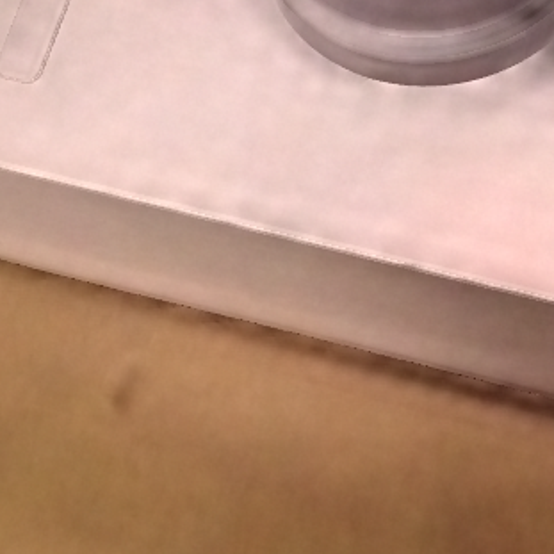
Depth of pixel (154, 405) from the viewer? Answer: 0.221 m
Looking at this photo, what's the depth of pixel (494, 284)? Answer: 0.112 m
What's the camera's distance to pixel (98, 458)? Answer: 0.222 m
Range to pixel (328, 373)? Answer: 0.211 m
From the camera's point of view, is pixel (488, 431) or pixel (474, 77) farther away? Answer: Pixel (488, 431)
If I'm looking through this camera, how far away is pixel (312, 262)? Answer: 0.134 m
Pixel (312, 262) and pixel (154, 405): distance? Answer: 0.100 m
